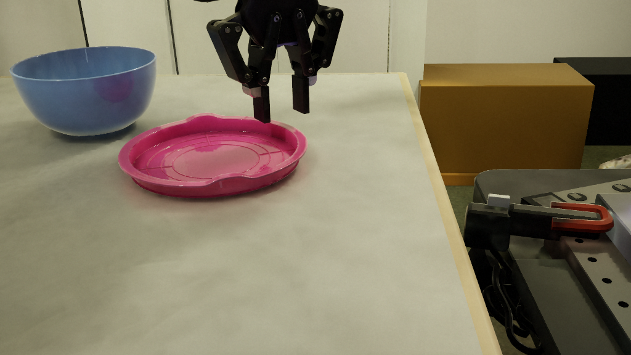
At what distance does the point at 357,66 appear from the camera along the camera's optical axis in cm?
219.2

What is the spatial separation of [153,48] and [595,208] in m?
1.996

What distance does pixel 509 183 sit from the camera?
0.584 m

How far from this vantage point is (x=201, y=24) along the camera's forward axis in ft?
7.091

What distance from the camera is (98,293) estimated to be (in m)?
0.392

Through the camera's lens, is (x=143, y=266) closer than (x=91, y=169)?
Yes

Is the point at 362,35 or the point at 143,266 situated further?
the point at 362,35

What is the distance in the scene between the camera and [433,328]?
0.353m

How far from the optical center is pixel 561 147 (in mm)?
2193

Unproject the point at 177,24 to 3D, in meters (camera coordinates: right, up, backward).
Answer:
(-0.490, 0.545, -2.166)

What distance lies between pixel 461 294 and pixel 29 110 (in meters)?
0.480

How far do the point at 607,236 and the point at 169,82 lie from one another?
607mm

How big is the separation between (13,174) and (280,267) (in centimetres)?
30.7

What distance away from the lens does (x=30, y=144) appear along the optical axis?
0.639 meters

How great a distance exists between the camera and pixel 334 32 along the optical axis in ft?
1.985

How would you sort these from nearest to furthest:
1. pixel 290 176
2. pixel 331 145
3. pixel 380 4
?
1. pixel 290 176
2. pixel 331 145
3. pixel 380 4

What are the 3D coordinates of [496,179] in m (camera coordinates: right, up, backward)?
(0.176, -0.002, -0.592)
